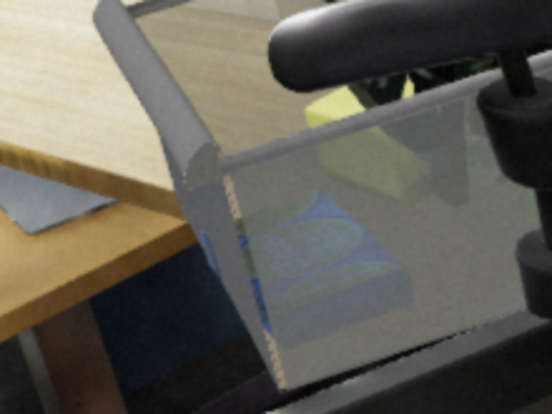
the surface at (x=550, y=304) distance from viewpoint: 85.6 centimeters.
the surface at (x=515, y=124) depth from viewpoint: 82.4 centimeters.
estimated depth of the surface at (x=339, y=38): 83.4 centimeters.
